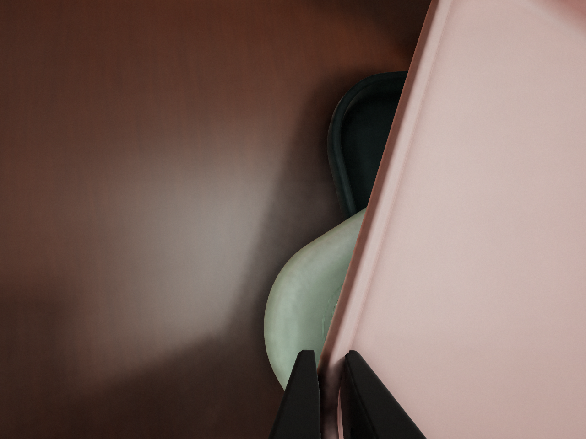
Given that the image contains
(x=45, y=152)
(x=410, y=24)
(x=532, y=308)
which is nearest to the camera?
(x=532, y=308)

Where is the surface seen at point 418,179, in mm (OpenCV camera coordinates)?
(35, -11, 107)

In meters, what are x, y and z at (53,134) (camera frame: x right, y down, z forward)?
(-0.087, -0.031, 0.139)

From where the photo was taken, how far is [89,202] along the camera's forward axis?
0.455 feet

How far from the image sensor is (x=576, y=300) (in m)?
0.12

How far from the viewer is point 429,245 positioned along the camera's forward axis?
4.16 inches

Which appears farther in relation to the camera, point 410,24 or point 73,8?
point 410,24

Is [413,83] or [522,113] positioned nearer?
[413,83]

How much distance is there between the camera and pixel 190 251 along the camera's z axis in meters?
0.15

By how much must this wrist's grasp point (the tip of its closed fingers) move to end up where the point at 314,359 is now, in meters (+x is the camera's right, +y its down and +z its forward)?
(-0.003, -0.006, -0.009)

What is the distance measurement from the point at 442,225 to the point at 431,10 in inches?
2.29

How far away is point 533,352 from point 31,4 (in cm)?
20.7

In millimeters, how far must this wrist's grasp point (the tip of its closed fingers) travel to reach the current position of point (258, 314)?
66

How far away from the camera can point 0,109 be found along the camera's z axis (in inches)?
5.31

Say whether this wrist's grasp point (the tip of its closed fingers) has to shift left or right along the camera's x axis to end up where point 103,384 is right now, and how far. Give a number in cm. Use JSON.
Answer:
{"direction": "left", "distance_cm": 7.3}

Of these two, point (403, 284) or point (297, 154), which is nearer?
point (403, 284)

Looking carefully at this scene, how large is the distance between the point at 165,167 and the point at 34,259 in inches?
2.16

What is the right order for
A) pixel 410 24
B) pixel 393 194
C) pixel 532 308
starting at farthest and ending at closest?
1. pixel 410 24
2. pixel 532 308
3. pixel 393 194

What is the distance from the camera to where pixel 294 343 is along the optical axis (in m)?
0.12

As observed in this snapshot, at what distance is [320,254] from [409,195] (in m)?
0.04

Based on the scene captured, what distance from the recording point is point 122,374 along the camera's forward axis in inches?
5.26

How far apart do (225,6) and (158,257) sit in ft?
0.36

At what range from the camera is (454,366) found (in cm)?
10.3

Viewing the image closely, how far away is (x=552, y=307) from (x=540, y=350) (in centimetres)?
1.3

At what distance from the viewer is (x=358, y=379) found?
7.1 cm

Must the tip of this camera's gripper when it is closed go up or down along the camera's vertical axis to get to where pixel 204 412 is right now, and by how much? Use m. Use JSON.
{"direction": "down", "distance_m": 0.036}

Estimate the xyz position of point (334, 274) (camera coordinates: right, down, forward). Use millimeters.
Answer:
(14, 18, 128)
